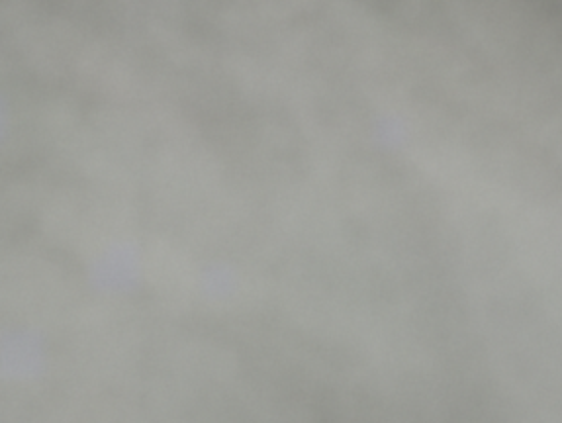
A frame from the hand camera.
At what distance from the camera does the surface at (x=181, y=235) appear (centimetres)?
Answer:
Approximately 19.7 centimetres.
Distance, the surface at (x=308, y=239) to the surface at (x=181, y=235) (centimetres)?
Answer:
Approximately 4.3 centimetres.
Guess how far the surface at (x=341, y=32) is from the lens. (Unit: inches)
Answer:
Approximately 15.1 inches.
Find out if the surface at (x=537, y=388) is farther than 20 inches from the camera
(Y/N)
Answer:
N.
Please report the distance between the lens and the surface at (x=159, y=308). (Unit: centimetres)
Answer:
Approximately 17.2 centimetres.
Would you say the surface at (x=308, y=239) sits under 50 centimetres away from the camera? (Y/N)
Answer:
Y.
